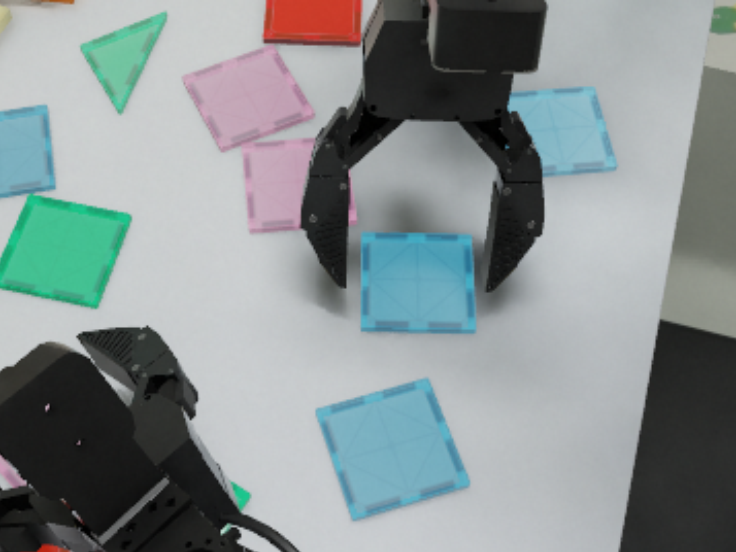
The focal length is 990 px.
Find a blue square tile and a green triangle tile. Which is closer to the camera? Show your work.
Blue square tile: pixel (392, 299), depth: about 65.3 cm
Green triangle tile: pixel (110, 56), depth: about 74.9 cm
Comparison: 65.3 < 74.9
Closer: blue square tile
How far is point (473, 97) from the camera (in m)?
0.542
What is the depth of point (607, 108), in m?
0.731
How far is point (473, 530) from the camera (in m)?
0.588
